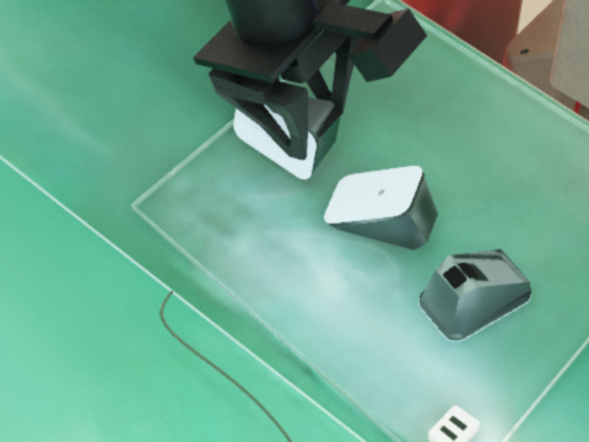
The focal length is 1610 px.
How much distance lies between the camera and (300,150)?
1.09 metres

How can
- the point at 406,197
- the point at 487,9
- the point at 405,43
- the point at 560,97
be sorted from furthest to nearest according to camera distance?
the point at 487,9 > the point at 560,97 > the point at 406,197 > the point at 405,43

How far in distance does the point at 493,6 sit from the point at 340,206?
0.91 metres

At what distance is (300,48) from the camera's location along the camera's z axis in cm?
103.2

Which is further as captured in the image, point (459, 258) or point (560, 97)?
point (560, 97)

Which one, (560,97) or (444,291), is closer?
(444,291)

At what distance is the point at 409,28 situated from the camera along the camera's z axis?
1004mm

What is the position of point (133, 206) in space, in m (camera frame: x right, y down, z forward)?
(-0.112, -0.010, 1.122)

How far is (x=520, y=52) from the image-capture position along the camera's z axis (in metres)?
1.81

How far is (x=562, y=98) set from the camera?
1.78 metres

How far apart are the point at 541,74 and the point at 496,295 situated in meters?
0.78

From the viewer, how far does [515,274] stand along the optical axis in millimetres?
1064

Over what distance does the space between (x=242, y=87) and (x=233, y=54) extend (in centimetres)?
2.3

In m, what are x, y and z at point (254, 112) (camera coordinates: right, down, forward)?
(-0.027, -0.073, 1.084)

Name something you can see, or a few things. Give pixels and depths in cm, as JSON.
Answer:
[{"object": "charging dock", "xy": [376, 209], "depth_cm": 107.6}]

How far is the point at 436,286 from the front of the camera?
1.05 metres

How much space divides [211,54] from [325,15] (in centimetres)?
8.2

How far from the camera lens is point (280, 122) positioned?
110.4 cm
